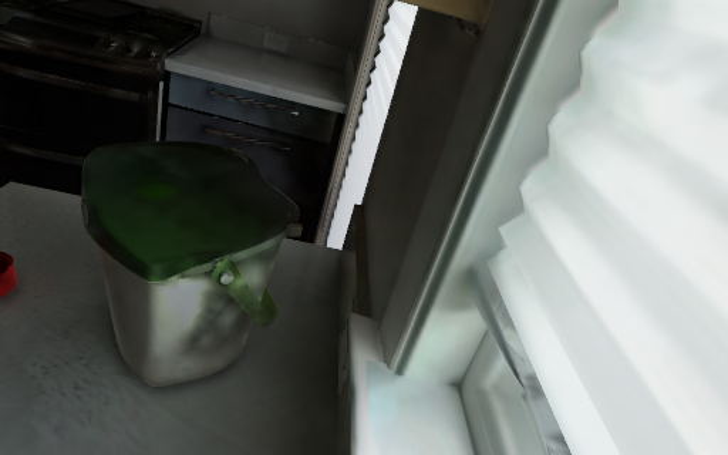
the point at (x=447, y=56) depth (from camera) (millimetres): 549
depth to the point at (x=367, y=299) (millimetres): 689
the large red measuring cup at (x=6, y=283) range from camera (millimetres): 653
the compost bin at (x=204, y=236) distance to camera (millimetres): 521
greater camera distance (the point at (x=9, y=185), the point at (x=253, y=151)): point at (x=253, y=151)
the point at (x=410, y=196) camera depth (millimetres): 581
